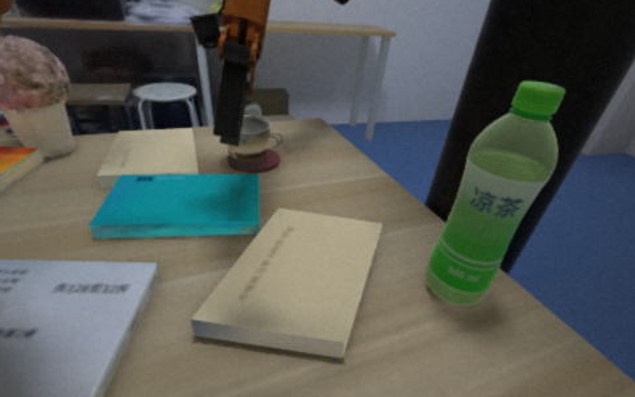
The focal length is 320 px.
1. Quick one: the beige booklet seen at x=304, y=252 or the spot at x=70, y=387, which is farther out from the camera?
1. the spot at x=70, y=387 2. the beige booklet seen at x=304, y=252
2.
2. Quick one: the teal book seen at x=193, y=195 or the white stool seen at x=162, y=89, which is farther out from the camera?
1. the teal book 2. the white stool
2.
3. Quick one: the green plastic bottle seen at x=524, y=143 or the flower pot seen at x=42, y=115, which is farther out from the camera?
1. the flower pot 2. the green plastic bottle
1.
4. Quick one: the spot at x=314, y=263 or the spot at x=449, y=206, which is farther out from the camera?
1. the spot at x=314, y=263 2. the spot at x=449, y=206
2.
